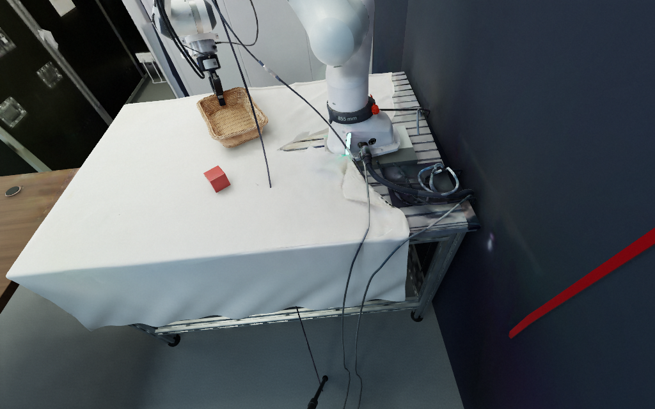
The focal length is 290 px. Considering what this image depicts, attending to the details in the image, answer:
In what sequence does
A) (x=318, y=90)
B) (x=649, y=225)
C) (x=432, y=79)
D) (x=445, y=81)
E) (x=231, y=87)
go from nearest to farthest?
(x=649, y=225) → (x=445, y=81) → (x=432, y=79) → (x=318, y=90) → (x=231, y=87)

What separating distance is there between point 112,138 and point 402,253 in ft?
3.730

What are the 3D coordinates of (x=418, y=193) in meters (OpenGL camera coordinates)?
(0.232, 0.027, -0.736)

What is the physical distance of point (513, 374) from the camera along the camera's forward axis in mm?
690

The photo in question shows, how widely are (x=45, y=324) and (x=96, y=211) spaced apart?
3.600 ft

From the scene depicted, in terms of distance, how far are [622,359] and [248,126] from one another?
3.497 ft

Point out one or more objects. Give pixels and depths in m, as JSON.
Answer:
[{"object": "red cube", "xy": [216, 177], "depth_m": 0.836}]

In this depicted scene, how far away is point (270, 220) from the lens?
78.2cm

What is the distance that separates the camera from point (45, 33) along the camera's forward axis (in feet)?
6.307

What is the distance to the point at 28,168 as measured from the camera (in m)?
1.827

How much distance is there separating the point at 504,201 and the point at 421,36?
72.2 cm

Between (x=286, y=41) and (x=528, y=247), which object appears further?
(x=286, y=41)

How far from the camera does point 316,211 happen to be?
786mm

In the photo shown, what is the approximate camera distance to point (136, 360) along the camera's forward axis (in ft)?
4.269

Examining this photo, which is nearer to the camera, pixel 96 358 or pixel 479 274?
pixel 479 274

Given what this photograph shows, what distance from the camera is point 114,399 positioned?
121.3 cm

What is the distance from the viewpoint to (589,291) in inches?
17.65

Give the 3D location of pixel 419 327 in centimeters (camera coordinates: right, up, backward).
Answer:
(40.6, -54.5, -127.9)
